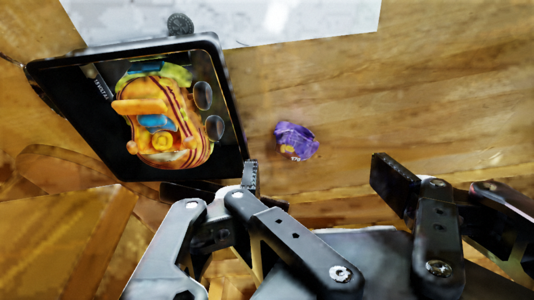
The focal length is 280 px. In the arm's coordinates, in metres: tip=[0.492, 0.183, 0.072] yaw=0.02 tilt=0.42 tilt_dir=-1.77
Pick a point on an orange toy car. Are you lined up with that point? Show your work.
Orange toy car: at (147, 93)
Spot straight below the gripper: (301, 54)
Offset right in the image ≈ -0.134 m
Offset up in the image ≈ -0.004 m
Image right, in the arm's axes = (cos(yaw), sin(yaw)) = (cos(0.02), sin(0.02)) = (1.000, 0.020)
Image up, in the arm's axes = (-sin(yaw), cos(yaw)) = (-0.020, 1.000)
Move = offset right × image right + offset up × image up = -0.134 × (1.000, 0.020) + (-0.004) × (-0.020, 1.000) = (-0.134, -0.007) m
Goal = tip + move = (0.492, 0.183) + (-0.134, -0.007) = (0.358, 0.176) m
Distance to move = √((-0.134)² + (-0.007)²) = 0.134 m
Lined up (within 0.02 m)? 0.134 ≥ 0.02, so no
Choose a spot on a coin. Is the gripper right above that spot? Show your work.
Coin: at (180, 23)
Spot straight below the gripper: (301, 54)
Offset right in the image ≈ -0.111 m
Offset up in the image ≈ 0.032 m
Image right, in the arm's axes = (cos(yaw), sin(yaw)) = (cos(0.02), sin(0.02)) = (1.000, 0.020)
Image up, in the arm's axes = (-sin(yaw), cos(yaw)) = (-0.020, 1.000)
Move = offset right × image right + offset up × image up = -0.111 × (1.000, 0.020) + 0.032 × (-0.020, 1.000) = (-0.112, 0.030) m
Goal = tip + move = (0.492, 0.183) + (-0.112, 0.030) = (0.380, 0.213) m
Distance to move = √((-0.112)² + 0.030²) = 0.116 m
Lined up (within 0.02 m)? 0.116 ≥ 0.02, so no
